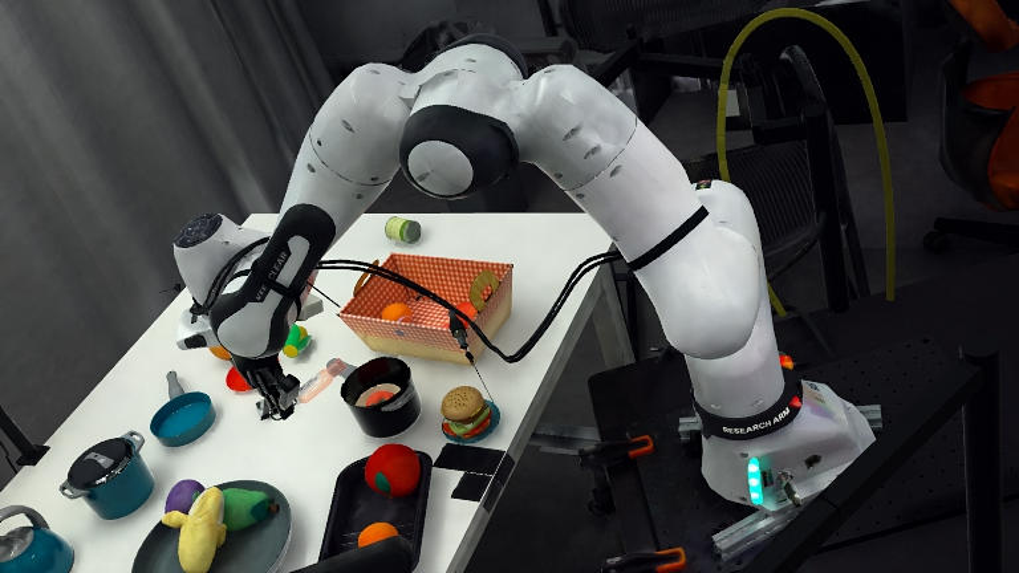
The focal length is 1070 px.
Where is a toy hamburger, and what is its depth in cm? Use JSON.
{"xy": [473, 410], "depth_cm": 161.7}
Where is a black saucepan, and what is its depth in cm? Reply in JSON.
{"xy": [389, 415], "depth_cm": 166.5}
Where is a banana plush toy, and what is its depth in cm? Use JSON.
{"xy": [195, 559], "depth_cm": 154.4}
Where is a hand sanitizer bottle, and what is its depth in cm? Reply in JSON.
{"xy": [316, 385], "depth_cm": 160.4}
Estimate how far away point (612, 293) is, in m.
2.018
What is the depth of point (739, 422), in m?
1.285
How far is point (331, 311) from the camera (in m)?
2.037
